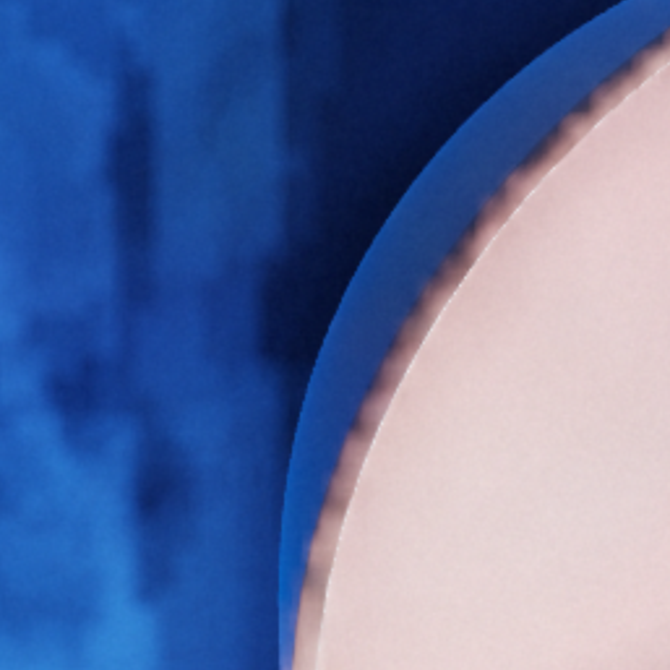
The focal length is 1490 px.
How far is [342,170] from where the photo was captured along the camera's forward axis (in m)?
0.12

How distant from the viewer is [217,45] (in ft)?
0.34

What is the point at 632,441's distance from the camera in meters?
0.15

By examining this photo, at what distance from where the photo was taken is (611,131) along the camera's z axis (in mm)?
126

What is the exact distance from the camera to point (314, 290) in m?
0.12

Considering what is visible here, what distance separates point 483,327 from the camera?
0.427ft

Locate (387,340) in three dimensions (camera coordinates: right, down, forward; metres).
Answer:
(0.003, 0.000, 0.095)

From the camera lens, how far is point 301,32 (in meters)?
0.11

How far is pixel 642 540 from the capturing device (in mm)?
163

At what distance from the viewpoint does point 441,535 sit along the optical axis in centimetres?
14.2

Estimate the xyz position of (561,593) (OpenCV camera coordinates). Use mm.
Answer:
(24, 28, 159)
